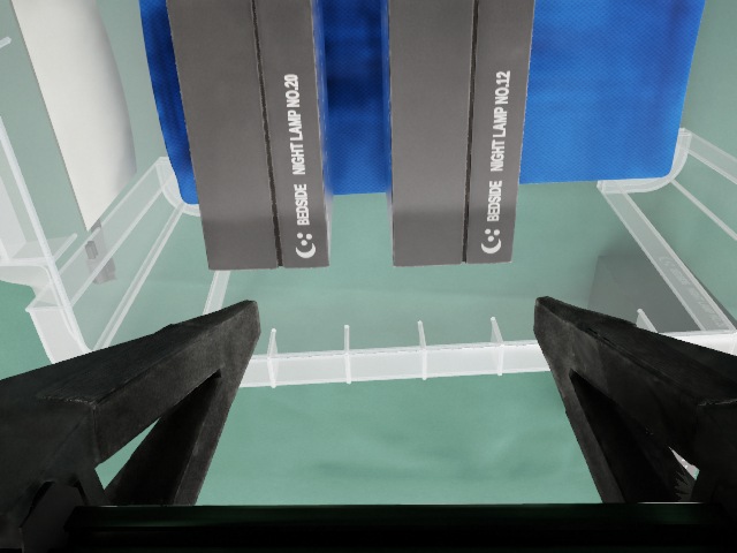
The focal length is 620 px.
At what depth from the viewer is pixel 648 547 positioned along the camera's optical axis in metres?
0.081

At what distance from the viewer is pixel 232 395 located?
15.2 centimetres

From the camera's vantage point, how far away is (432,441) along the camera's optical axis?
49.3cm

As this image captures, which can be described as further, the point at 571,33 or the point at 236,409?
the point at 236,409

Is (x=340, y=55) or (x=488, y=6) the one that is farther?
(x=340, y=55)

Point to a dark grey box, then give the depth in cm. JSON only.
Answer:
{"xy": [210, 93], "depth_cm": 23.2}

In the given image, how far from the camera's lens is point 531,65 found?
1.038 ft

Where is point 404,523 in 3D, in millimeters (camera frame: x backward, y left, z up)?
(-85, -5, -34)

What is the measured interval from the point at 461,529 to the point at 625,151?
30.2 cm

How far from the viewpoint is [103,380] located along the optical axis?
0.333 feet

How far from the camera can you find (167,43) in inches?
11.91

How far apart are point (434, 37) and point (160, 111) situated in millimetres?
157

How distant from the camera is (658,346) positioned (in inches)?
4.51

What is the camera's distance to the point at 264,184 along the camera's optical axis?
25.0 centimetres

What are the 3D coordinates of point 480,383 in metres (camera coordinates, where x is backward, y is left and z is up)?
(-0.462, -0.084, -0.080)

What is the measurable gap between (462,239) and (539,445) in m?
0.297

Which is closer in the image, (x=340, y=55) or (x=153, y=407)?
(x=153, y=407)

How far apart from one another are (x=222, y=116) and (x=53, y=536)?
0.594ft
